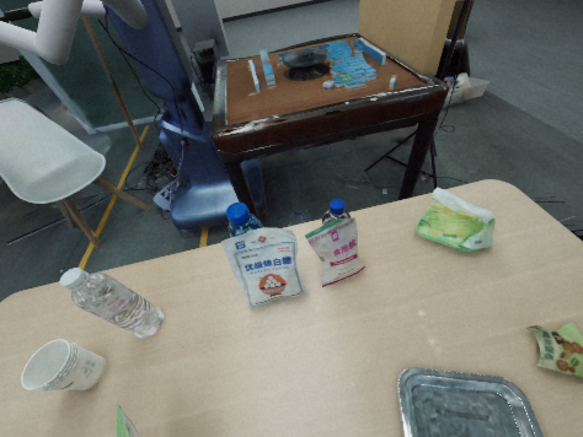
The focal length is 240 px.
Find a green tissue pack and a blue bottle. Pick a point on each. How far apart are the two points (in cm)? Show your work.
Green tissue pack: at (477, 233), depth ≈ 50.5 cm
Blue bottle: at (236, 231), depth ≈ 44.3 cm
Gap in the image plane ≈ 48.9 cm
Depth gap = 50.5 − 44.3 = 6.2 cm
Straight-line distance = √(gap in the image plane² + depth gap²) = √(48.9² + 6.2²) = 49.3 cm
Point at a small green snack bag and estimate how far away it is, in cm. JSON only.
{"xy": [577, 357], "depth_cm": 38.2}
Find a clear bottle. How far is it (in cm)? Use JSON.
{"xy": [146, 318], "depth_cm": 48.3}
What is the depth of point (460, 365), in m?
0.415
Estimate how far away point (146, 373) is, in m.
0.467
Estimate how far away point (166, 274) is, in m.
0.607
